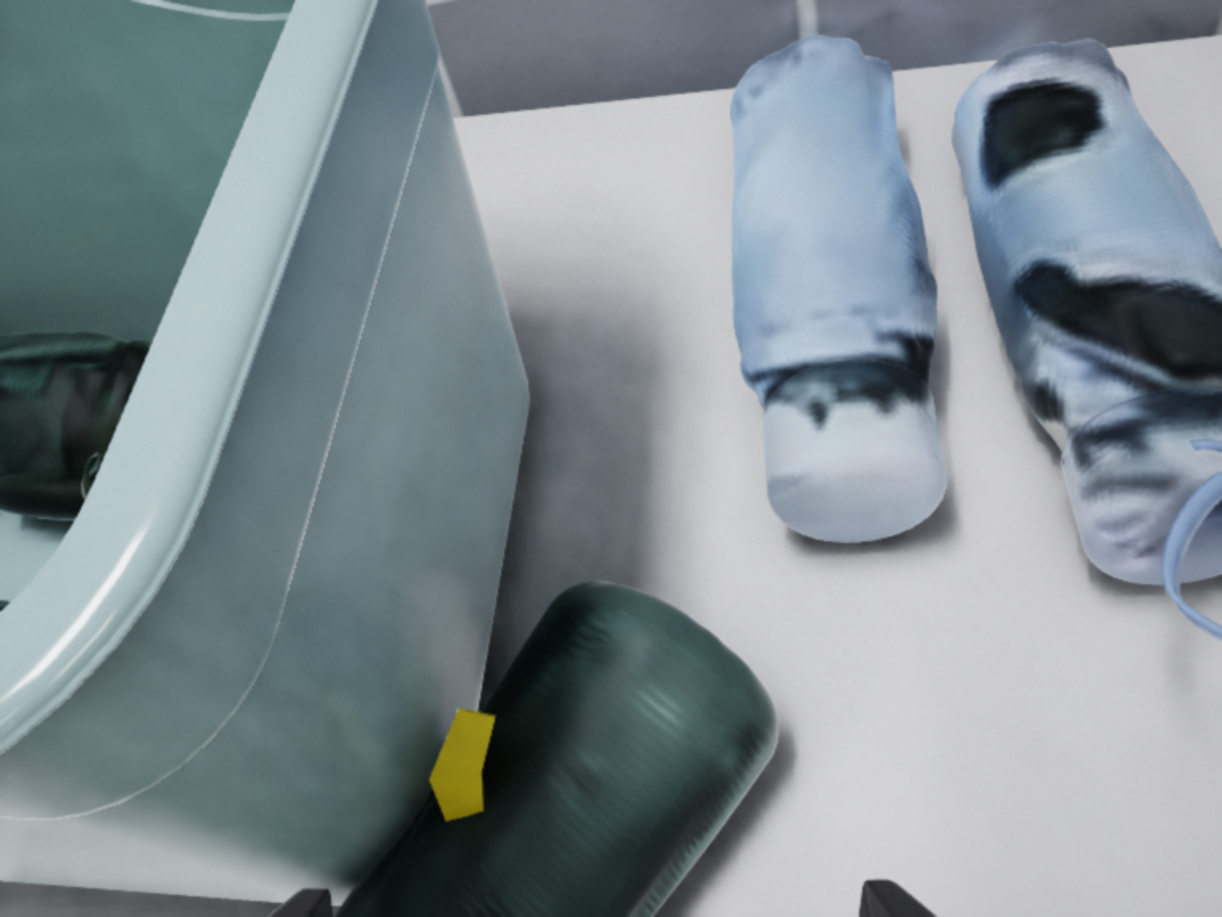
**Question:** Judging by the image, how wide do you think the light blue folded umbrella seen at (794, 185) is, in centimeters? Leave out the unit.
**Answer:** 5.7

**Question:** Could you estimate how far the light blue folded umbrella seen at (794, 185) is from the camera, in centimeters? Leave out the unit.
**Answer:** 30.1

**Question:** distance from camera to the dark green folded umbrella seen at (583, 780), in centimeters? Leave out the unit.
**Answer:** 22.1

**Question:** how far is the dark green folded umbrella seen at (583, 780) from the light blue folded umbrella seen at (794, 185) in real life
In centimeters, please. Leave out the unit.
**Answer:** 17.8

